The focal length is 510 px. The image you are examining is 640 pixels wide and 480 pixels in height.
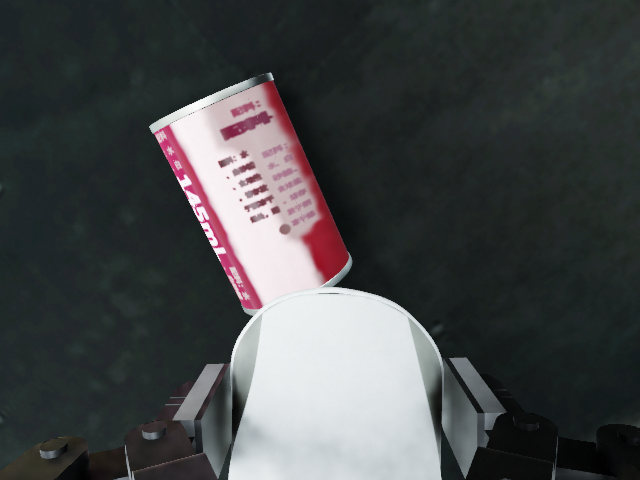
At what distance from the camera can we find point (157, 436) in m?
0.104

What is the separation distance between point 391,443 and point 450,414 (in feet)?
0.081

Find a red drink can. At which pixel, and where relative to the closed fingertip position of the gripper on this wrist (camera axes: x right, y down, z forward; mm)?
[248, 201], offset (-32, -60, 42)

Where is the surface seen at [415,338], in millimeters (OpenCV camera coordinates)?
(25, 26, 134)

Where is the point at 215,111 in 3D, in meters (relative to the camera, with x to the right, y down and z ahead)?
(-0.038, -0.046, 0.182)

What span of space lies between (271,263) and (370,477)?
9.6 centimetres

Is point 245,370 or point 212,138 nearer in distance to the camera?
point 245,370

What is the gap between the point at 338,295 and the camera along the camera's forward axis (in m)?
0.136

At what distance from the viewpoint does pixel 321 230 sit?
0.677 feet

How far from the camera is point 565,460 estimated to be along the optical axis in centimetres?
10.1

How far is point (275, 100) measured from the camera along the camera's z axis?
7.79 inches

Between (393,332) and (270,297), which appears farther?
(270,297)

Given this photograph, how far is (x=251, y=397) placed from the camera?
0.418 ft

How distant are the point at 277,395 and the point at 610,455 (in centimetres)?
7.1

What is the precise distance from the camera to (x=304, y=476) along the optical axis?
0.122 metres

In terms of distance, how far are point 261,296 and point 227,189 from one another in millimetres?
46

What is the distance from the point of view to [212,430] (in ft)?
0.407

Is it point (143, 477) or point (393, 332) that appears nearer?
point (143, 477)
